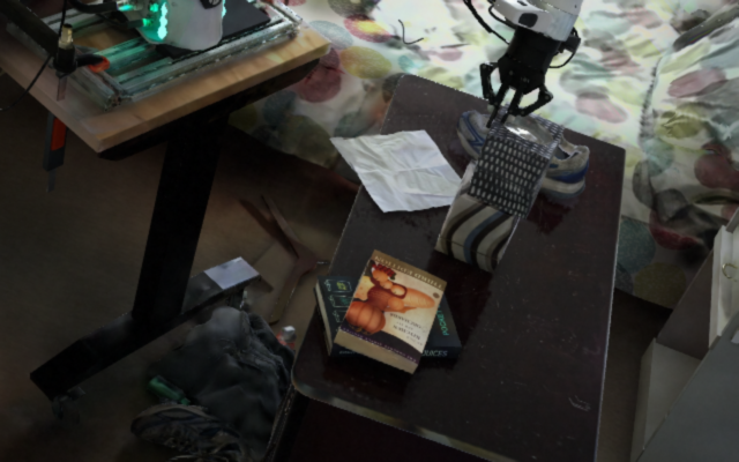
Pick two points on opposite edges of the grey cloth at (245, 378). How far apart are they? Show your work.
Physical size ≈ 27.8 cm
Edge pixels: (188, 331), (279, 406)
Apparent size = √((279 - 188)² + (406 - 331)²) = 118 px
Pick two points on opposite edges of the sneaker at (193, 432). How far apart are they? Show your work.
Physical size ≈ 22.8 cm
Edge pixels: (131, 432), (239, 432)
Apparent size = 239 - 131 = 108 px
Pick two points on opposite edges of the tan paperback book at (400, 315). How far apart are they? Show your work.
Physical size ≈ 13.1 cm
Edge pixels: (353, 295), (430, 328)
Apparent size = √((430 - 353)² + (328 - 295)²) = 84 px
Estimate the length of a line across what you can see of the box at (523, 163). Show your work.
Physical size ≈ 11.4 cm
Edge pixels: (482, 146), (546, 173)
Apparent size = √((546 - 482)² + (173 - 146)²) = 69 px
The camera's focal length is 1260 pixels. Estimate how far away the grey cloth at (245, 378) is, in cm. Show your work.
Depth = focal length · physical size / apparent size = 1260 · 27.8 / 118 = 296.8 cm
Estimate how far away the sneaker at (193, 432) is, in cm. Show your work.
Depth = focal length · physical size / apparent size = 1260 · 22.8 / 108 = 266.0 cm
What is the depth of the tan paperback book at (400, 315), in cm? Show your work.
Depth = focal length · physical size / apparent size = 1260 · 13.1 / 84 = 196.5 cm
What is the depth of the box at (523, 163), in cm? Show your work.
Depth = focal length · physical size / apparent size = 1260 · 11.4 / 69 = 208.2 cm
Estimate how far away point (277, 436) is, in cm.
267.2
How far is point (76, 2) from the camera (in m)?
2.355
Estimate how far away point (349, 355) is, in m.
1.957
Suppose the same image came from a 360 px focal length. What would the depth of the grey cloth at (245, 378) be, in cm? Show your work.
Depth = focal length · physical size / apparent size = 360 · 27.8 / 118 = 84.8 cm
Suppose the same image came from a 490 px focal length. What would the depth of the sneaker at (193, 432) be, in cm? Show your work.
Depth = focal length · physical size / apparent size = 490 · 22.8 / 108 = 103.4 cm
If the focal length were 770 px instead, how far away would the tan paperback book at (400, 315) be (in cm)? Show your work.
Depth = focal length · physical size / apparent size = 770 · 13.1 / 84 = 120.1 cm
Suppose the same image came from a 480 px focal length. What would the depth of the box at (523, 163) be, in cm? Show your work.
Depth = focal length · physical size / apparent size = 480 · 11.4 / 69 = 79.3 cm
